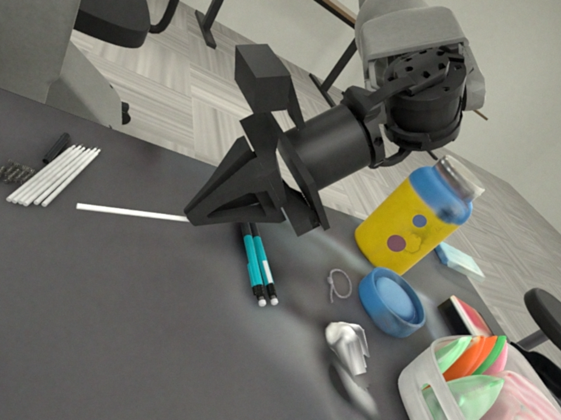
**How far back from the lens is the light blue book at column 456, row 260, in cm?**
71.7 centimetres

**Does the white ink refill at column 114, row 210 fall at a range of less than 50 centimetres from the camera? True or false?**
true

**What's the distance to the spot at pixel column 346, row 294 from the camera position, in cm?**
46.3 centimetres

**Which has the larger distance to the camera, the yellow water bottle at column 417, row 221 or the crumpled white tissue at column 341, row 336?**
the yellow water bottle

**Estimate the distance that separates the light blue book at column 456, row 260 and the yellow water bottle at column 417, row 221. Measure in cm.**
28.6 centimetres

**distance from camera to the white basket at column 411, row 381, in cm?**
37.1 centimetres

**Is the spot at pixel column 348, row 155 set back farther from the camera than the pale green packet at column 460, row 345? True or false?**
false

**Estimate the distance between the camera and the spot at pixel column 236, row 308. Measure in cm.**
35.0 centimetres

